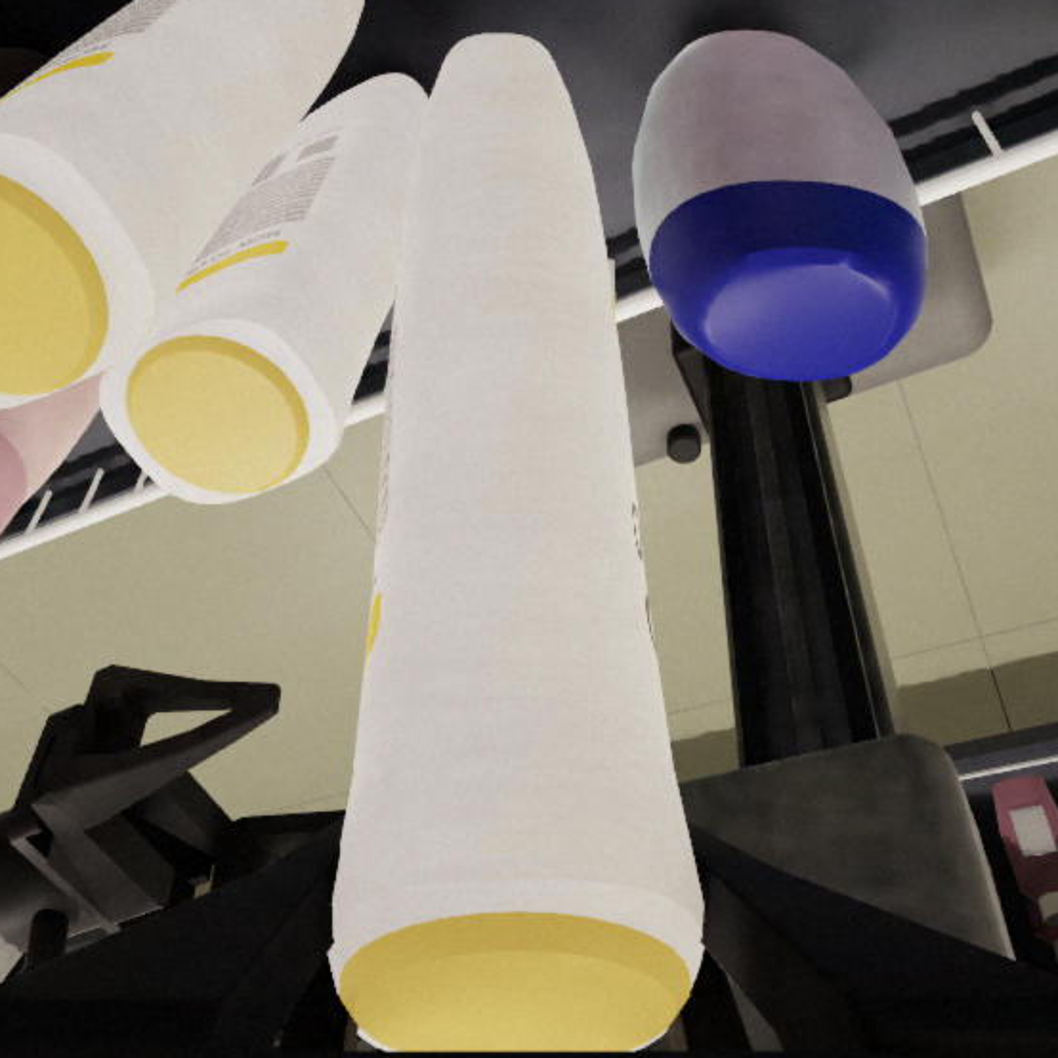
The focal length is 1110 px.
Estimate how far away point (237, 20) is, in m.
0.235
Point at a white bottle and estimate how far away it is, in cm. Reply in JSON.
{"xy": [487, 755], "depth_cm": 12.4}
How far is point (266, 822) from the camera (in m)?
0.481
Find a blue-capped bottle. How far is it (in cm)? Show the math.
Position in the image: (822, 134)
Opposite edges: (634, 157), (887, 125)
Apparent size = √((887 − 634)² + (157 − 125)²) = 255 px
Actual size ≈ 6.4 cm
Depth = focal length × actual size ÷ apparent size = 1110 × 6.4 ÷ 255 = 27.9 cm
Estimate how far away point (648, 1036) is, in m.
0.139
